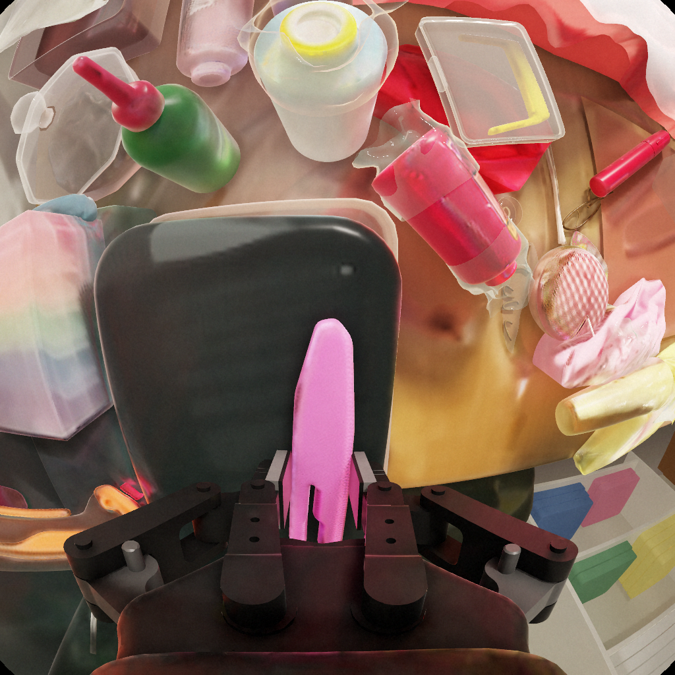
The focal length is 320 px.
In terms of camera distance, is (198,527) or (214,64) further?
(214,64)

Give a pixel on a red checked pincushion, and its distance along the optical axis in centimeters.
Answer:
(557, 294), 18.9 centimeters

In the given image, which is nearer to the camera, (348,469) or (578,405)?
(348,469)

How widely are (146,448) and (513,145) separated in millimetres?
281

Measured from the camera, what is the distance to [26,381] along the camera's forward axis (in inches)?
3.96

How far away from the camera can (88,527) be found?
12.8cm

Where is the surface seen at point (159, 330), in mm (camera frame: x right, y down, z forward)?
(-78, -3, 126)

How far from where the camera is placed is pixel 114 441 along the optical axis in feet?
0.547

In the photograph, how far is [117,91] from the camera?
76mm

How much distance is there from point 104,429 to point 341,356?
16.5 cm

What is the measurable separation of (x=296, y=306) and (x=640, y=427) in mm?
366

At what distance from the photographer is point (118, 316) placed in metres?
0.123

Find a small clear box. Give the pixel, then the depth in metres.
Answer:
(511, 82), 0.127 metres

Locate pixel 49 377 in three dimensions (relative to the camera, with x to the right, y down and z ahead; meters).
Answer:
(-0.128, 0.018, 0.102)

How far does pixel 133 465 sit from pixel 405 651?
18.8 centimetres

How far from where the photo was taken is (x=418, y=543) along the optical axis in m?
0.094

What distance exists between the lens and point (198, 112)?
0.117m

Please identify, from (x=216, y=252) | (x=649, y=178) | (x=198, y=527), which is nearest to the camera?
(x=198, y=527)

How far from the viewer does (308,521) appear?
163 millimetres

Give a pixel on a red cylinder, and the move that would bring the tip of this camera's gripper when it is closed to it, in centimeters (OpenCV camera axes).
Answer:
[430,175], offset (5.4, -14.5, 0.2)
